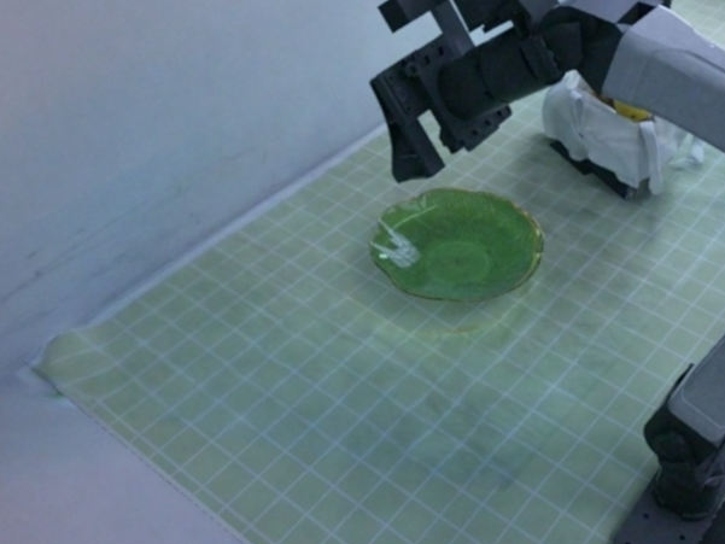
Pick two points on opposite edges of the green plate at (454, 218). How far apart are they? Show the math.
Actual size ≈ 22.7 cm
Edges: (373, 234), (542, 255)
Size in pixels = sqrt((542 - 373)^2 + (255 - 234)^2) = 170 px
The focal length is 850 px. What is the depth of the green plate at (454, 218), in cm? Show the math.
Distance = focal length * actual size / size in pixels = 850 * 22.7 / 170 = 113.5 cm
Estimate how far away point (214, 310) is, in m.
1.077
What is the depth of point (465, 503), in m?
0.880
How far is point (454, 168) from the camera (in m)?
1.321
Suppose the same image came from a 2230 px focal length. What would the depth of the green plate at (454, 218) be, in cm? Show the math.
Distance = focal length * actual size / size in pixels = 2230 * 22.7 / 170 = 297.8 cm
